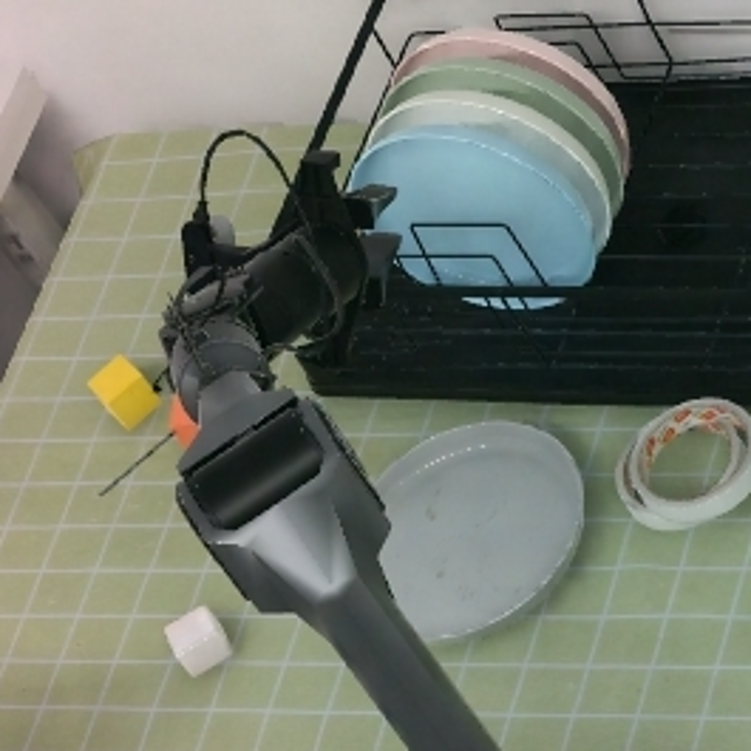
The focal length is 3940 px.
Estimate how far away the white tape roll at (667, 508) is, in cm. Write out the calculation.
Physical size ~ 9.2 cm
Edge pixels: (649, 509), (745, 414)
Apparent size = sqrt((745 - 649)**2 + (509 - 414)**2) = 135 px
Distance = focal length * physical size / apparent size = 3940 * 9.2 / 135 = 268.5 cm
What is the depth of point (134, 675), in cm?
279.6
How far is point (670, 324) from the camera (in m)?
2.78
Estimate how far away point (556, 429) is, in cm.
277.9
